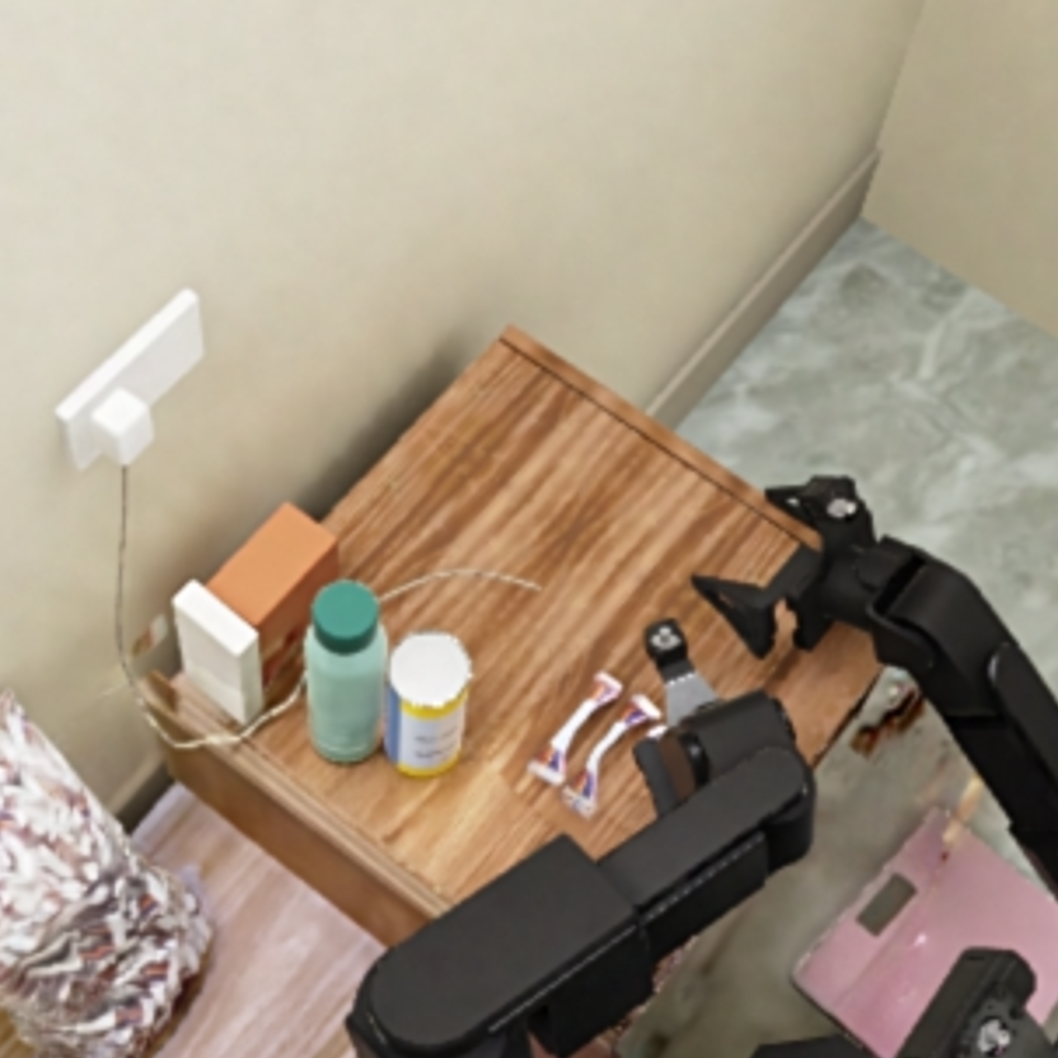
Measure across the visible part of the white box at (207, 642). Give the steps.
Physical span ≈ 8.8 cm
Endpoints: (174, 615), (261, 688)
Span in pixels = sqrt((261 - 174)^2 + (688 - 615)^2) = 114 px
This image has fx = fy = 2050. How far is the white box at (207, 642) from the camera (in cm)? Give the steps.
Depth = focal length * physical span / span in pixels = 2050 * 8.8 / 114 = 158.2 cm
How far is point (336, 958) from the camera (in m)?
1.668
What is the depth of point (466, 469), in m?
1.693
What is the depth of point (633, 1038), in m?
2.296
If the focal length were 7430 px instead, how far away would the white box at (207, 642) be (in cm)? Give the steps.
Depth = focal length * physical span / span in pixels = 7430 * 8.8 / 114 = 573.5 cm
